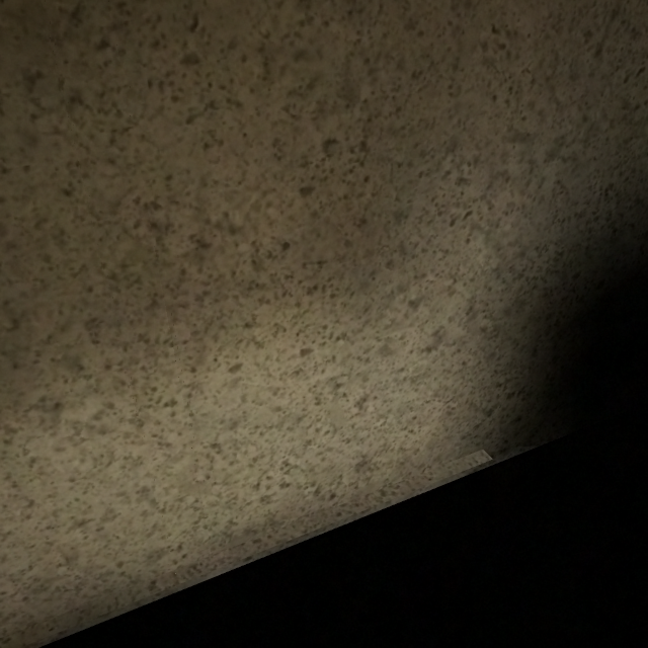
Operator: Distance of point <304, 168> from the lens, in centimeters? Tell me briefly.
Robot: Point <304, 168> sits about 52.1 centimetres away.
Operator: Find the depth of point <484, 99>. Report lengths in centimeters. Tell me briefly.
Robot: It's roughly 56.1 centimetres from the lens.
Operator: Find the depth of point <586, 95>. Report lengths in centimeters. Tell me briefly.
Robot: Depth: 60.3 centimetres.
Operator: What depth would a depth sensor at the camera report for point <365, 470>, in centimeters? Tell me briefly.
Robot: It's 69.6 centimetres away.
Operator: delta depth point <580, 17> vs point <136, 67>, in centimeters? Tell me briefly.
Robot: 12.3 centimetres.
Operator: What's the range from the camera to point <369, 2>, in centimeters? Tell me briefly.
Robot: Around 48.6 centimetres.
